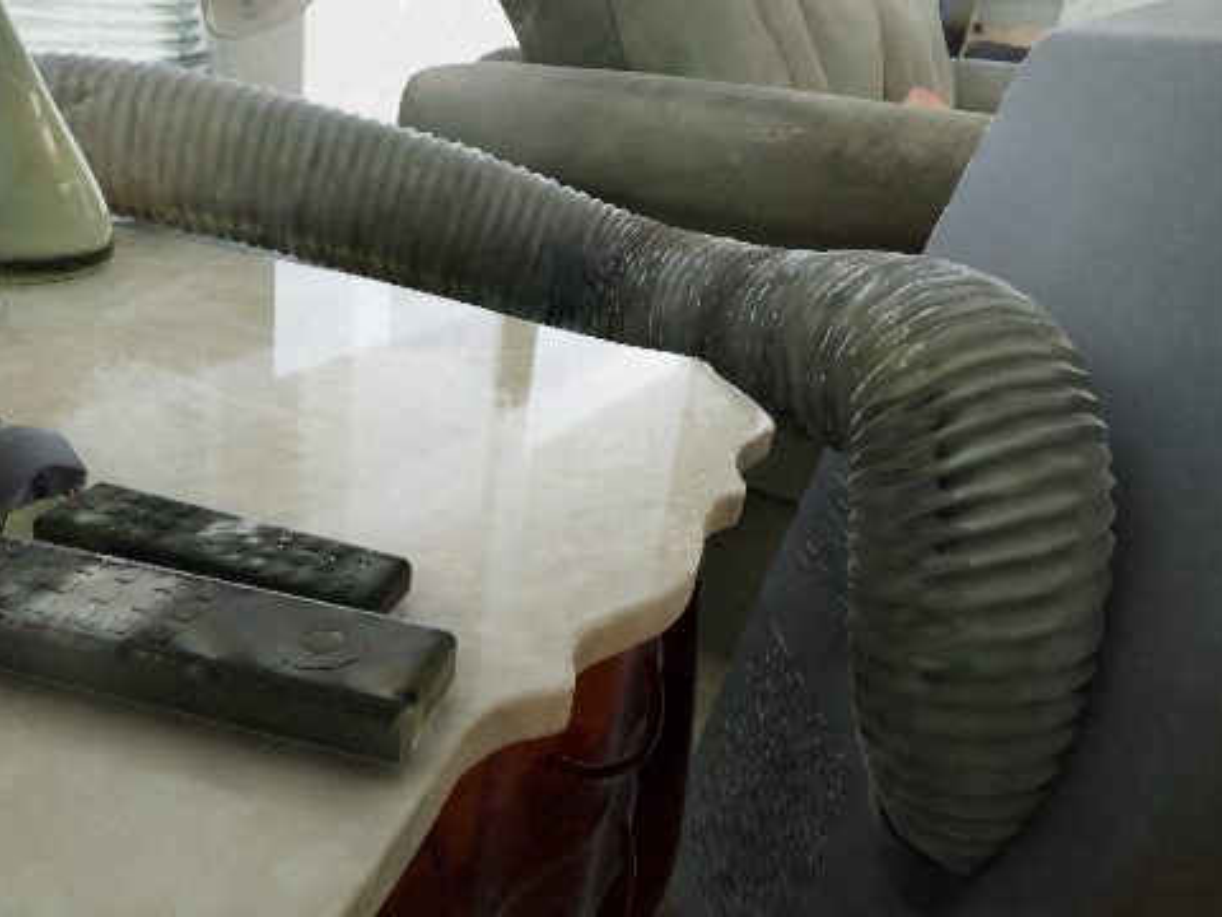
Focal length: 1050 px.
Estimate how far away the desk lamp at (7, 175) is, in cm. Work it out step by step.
Physical size ≈ 17.9 cm
Endpoints: (7, 13), (7, 284)
Size in the image = 284 − 13 = 271 px
Depth = focal length × physical size / size in the image = 1050 × 17.9 / 271 = 69.4 cm
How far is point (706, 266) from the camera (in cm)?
76.9
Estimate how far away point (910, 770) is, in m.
0.556
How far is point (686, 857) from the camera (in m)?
0.964
